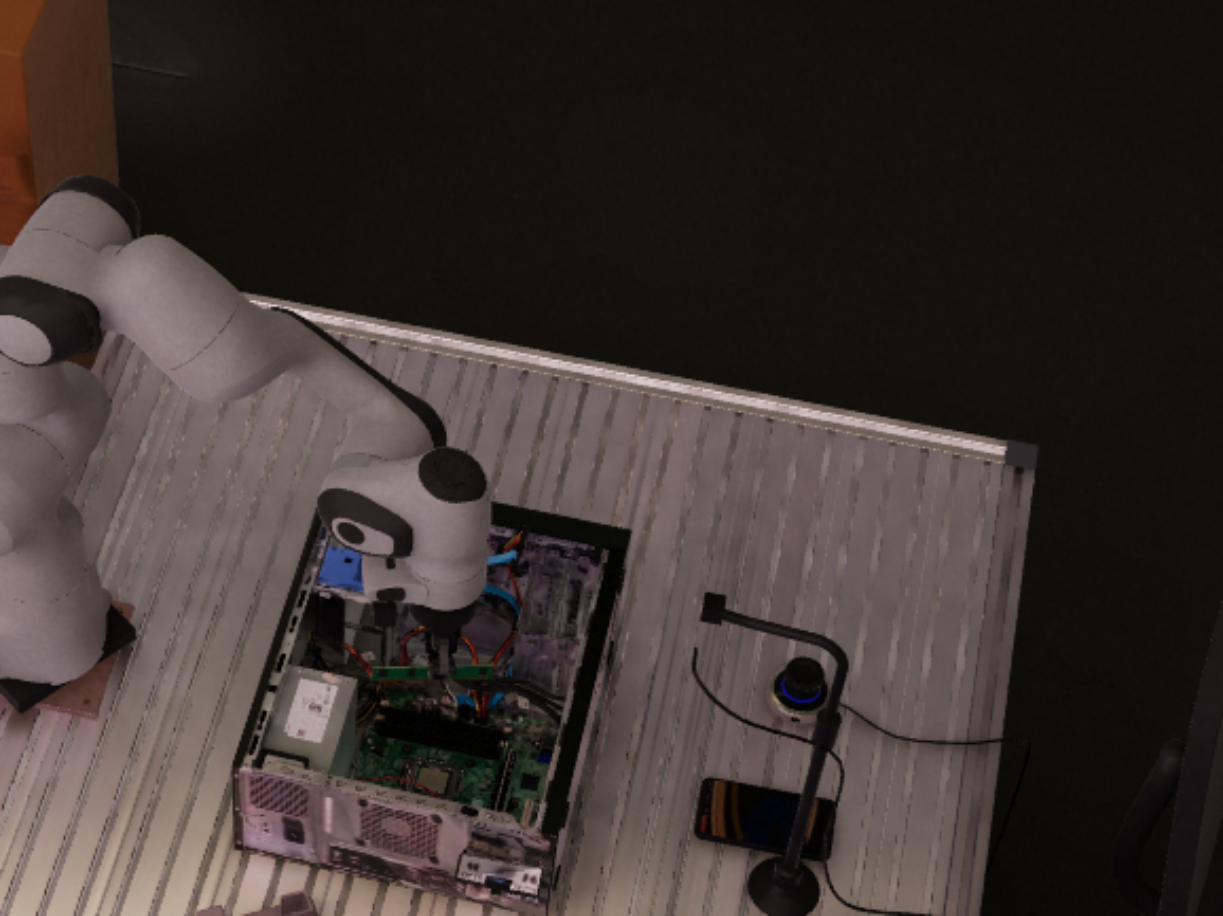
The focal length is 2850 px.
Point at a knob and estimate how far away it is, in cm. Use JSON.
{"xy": [788, 688], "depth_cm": 336.9}
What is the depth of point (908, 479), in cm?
361.6
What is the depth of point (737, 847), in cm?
327.2
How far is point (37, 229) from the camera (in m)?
2.821
